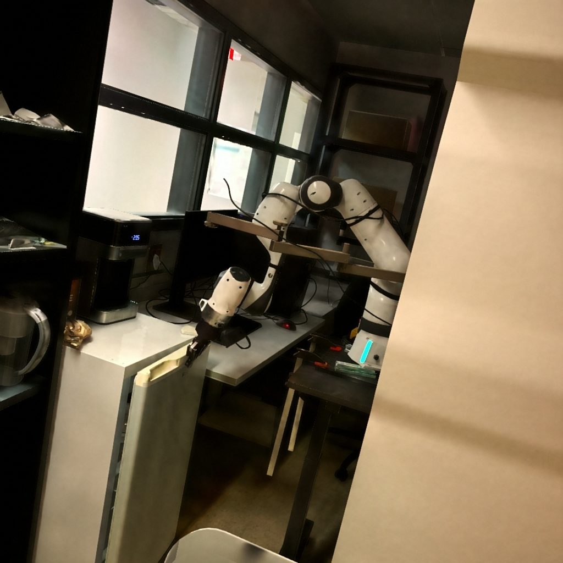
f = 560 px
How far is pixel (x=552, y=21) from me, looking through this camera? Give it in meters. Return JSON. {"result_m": 0.7}
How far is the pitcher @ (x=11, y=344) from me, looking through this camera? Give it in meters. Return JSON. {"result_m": 1.5}
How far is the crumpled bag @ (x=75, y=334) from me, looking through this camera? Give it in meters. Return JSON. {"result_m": 1.6}
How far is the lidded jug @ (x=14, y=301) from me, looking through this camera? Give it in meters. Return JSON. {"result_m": 1.5}
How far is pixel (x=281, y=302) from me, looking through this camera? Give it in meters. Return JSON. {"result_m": 3.0}
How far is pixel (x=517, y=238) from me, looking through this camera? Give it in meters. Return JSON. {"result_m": 0.8}
